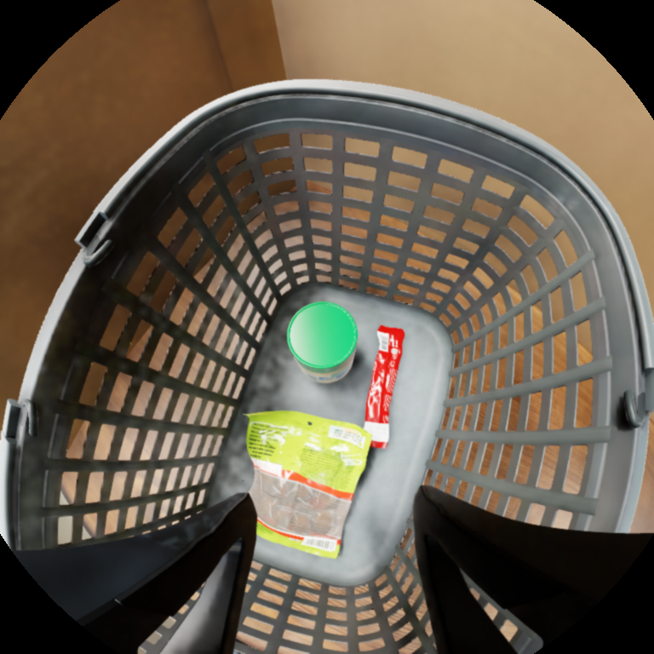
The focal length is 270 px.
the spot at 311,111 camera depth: 0.147m
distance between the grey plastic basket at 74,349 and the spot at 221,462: 0.236m
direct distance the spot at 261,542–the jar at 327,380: 0.221m
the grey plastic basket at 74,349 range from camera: 0.091m
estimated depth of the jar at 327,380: 0.285m
